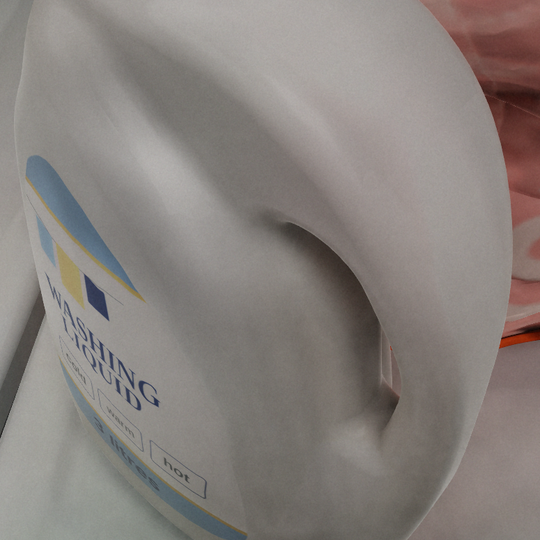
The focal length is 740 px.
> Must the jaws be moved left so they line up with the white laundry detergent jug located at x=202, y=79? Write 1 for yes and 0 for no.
1
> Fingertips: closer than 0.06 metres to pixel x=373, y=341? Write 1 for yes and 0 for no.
0
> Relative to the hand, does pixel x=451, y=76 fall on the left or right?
right
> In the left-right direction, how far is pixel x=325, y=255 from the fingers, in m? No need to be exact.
right by 0.03 metres
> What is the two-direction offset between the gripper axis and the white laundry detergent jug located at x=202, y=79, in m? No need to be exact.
left by 0.01 metres; up by 0.06 metres
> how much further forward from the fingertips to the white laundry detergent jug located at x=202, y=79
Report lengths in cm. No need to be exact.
roughly 6 centimetres
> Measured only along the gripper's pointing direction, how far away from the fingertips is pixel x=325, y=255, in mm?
roughly 102 millimetres
